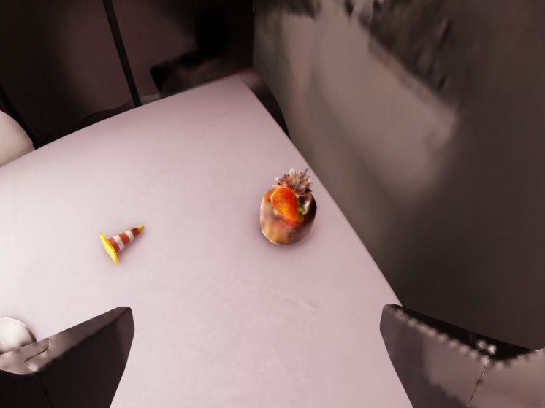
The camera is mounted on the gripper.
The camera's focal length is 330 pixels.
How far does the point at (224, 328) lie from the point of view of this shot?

29.2 cm.

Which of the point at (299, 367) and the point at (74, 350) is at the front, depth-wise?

The point at (74, 350).

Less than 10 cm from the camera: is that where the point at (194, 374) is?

No.

